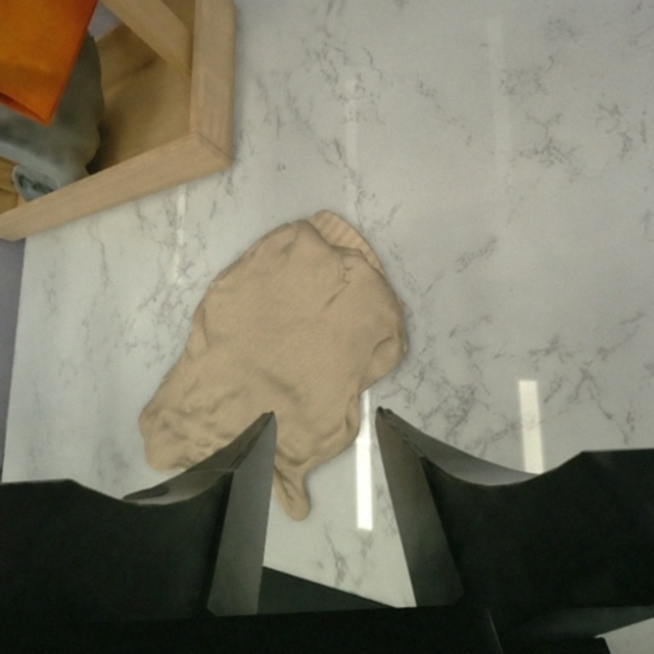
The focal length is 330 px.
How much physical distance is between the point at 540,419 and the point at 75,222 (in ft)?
2.360

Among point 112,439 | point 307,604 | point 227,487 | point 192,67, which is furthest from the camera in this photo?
point 112,439

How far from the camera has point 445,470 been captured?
75 millimetres

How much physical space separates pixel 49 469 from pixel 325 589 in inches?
19.42

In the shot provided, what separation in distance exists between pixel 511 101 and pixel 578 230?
127mm

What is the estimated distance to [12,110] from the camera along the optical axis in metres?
0.371

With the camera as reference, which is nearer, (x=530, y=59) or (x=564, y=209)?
(x=564, y=209)

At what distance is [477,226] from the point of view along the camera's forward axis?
0.928 ft

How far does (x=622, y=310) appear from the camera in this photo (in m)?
0.235

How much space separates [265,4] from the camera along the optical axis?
42.3cm

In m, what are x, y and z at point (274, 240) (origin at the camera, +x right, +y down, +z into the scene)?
(-0.059, -0.097, 0.370)

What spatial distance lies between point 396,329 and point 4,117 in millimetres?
485

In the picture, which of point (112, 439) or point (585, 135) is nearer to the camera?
point (585, 135)

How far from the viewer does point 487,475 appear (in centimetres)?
6.7

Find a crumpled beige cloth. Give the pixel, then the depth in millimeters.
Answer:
(245, 343), 372 millimeters

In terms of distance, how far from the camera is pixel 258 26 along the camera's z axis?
424 millimetres

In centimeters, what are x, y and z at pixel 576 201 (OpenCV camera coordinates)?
(19.2, -9.6, 25.3)

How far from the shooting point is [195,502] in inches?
2.51
